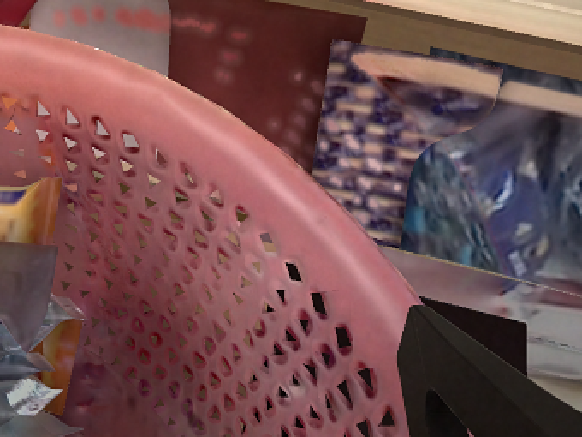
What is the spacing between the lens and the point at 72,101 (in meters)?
0.216

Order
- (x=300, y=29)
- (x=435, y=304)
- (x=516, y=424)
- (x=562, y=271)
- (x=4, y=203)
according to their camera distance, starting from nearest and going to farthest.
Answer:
(x=516, y=424) → (x=4, y=203) → (x=435, y=304) → (x=300, y=29) → (x=562, y=271)

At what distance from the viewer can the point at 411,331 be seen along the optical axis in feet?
0.384

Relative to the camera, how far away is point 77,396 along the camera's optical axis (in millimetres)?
281

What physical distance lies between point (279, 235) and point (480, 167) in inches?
10.47

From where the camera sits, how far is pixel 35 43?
20.6 cm

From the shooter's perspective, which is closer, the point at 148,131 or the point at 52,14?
the point at 148,131

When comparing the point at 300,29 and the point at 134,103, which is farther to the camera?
the point at 300,29

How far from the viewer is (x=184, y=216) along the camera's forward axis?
233 millimetres

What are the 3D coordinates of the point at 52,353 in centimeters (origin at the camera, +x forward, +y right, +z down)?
(27.4, -11.1, 6.2)

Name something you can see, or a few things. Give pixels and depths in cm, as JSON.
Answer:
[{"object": "yellow cracker packet", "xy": [0, 209], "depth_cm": 23.1}, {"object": "pink plastic basket", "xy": [197, 127], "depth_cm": 20.4}]

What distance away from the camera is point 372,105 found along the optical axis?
41.6 centimetres

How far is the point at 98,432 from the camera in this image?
276 millimetres

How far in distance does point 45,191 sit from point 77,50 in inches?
2.54

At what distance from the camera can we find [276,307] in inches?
8.79

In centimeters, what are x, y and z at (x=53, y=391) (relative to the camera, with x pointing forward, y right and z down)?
(26.0, -10.4, 7.5)

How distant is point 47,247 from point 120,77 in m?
0.079
